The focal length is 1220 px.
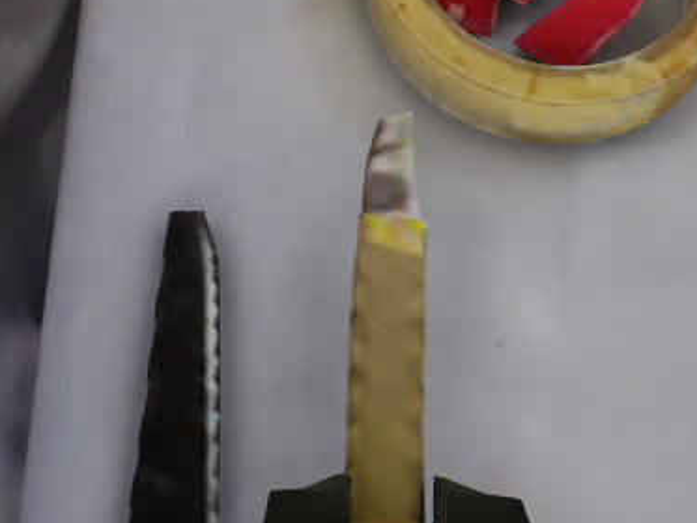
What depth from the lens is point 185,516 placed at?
0.257m

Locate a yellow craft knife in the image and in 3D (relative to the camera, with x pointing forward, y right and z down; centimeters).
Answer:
(400, 316), at (23.5, 1.0, 1.1)

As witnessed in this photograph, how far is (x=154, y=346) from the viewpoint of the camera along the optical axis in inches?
10.62

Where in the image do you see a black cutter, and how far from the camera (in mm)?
(189, 396), 266 mm

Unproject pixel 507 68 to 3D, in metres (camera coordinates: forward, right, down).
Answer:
(0.280, 0.037, -0.045)

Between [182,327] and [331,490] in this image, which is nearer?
[331,490]

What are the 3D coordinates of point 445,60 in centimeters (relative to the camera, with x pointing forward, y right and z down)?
(28.0, 2.2, -4.6)

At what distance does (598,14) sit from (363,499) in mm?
139

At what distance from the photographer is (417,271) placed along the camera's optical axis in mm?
238

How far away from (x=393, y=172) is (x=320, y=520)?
8.8cm

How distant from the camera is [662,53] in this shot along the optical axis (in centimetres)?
28.2

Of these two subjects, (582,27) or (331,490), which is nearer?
(331,490)

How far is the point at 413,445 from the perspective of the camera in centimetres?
22.7

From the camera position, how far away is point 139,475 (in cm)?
26.0

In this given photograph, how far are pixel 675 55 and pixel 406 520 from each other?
129 millimetres

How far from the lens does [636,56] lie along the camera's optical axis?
28.1cm

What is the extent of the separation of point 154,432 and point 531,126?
0.369 feet

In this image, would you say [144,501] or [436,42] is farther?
[436,42]

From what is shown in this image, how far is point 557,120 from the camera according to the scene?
0.934ft
